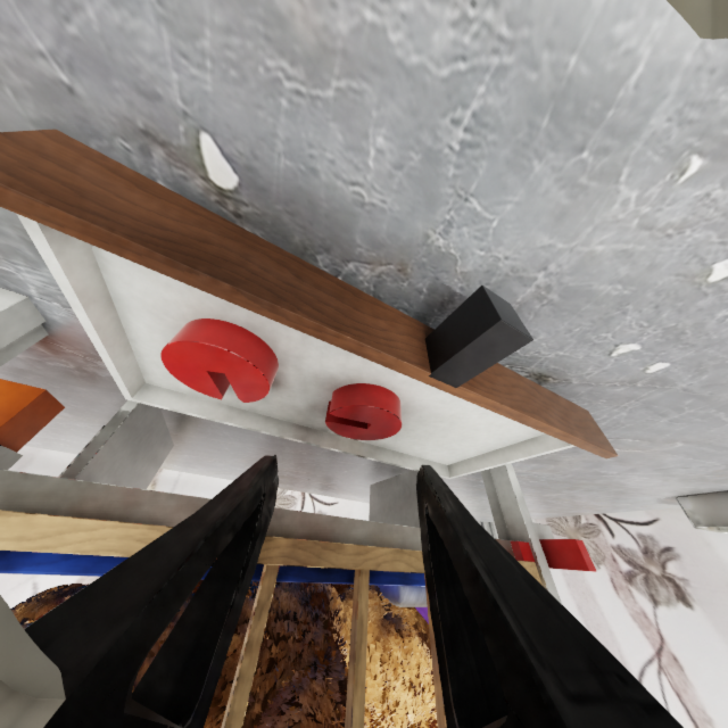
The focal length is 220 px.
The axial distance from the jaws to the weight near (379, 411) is 2.5 centimetres.
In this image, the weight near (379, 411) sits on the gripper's right.
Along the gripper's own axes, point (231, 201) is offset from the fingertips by 3.8 centimetres left, 10.2 centimetres up and 2.5 centimetres forward.
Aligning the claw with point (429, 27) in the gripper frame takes 2.1 centimetres right and 13.1 centimetres up.
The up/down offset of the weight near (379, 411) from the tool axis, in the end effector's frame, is 1.5 centimetres up.
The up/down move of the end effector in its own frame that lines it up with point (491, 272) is 8.0 centimetres up.
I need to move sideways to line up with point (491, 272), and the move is 5.7 centimetres right.
